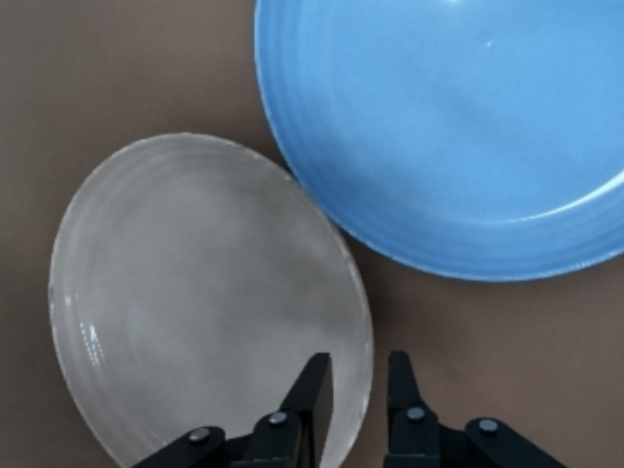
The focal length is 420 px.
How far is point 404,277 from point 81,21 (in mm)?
248

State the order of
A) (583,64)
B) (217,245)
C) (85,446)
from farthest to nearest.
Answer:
(85,446) → (217,245) → (583,64)

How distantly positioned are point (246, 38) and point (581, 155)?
0.576ft

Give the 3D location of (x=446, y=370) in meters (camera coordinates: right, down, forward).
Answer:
(0.067, 0.066, 0.197)

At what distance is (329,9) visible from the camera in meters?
0.19

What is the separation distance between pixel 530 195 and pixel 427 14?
92 mm

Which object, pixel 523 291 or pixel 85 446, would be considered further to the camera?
pixel 85 446

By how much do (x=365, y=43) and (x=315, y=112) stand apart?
40mm

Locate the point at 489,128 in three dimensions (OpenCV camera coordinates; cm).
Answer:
(7.7, -4.6, 16.5)

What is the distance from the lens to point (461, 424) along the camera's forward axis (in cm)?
19.8

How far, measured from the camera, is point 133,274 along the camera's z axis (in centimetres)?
28.0

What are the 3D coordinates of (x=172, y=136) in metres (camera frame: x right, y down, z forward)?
(-0.064, -0.049, 0.220)

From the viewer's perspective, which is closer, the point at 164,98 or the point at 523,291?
the point at 523,291

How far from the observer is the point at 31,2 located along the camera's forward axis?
29.5cm

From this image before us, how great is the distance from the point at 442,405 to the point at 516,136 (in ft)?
0.44

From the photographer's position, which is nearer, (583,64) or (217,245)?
(583,64)

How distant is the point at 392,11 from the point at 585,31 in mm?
83

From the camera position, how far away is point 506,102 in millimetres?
160

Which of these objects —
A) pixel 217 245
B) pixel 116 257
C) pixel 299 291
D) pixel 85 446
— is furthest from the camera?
pixel 85 446

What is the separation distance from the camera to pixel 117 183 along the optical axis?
260mm

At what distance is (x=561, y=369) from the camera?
170 mm

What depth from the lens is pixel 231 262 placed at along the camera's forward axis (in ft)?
0.80

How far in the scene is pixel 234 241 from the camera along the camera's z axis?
9.46 inches
